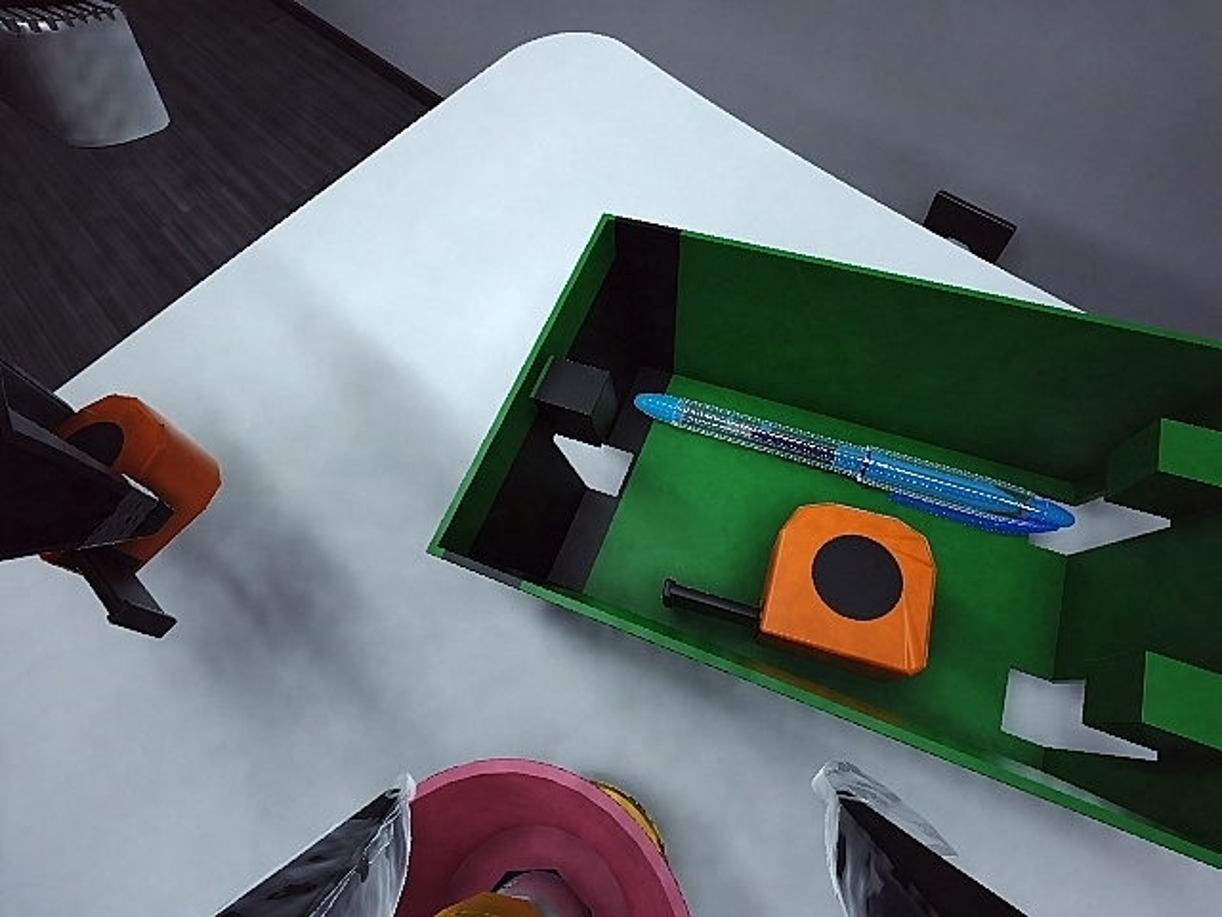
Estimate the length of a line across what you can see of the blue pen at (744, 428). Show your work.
Physical size ≈ 8.6 cm
Opposite edges: (635, 398), (864, 463)
Size in pixels = sqrt((864 - 635)^2 + (463 - 398)^2) = 238 px
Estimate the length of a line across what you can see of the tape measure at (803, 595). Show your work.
Physical size ≈ 4.9 cm
Opposite edges: (786, 653), (831, 502)
Size in pixels = sqrt((831 - 786)^2 + (653 - 502)^2) = 158 px
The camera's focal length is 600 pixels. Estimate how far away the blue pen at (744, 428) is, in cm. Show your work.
Depth = focal length * physical size / size in pixels = 600 * 8.6 / 238 = 21.7 cm
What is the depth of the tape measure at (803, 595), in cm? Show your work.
Depth = focal length * physical size / size in pixels = 600 * 4.9 / 158 = 18.6 cm
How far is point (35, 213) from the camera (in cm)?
141.4
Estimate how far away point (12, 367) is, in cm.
17.9
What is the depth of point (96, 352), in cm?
120.4
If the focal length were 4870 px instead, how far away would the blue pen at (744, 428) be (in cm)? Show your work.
Depth = focal length * physical size / size in pixels = 4870 * 8.6 / 238 = 176.0 cm
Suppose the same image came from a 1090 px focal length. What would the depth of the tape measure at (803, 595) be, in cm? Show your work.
Depth = focal length * physical size / size in pixels = 1090 * 4.9 / 158 = 33.8 cm
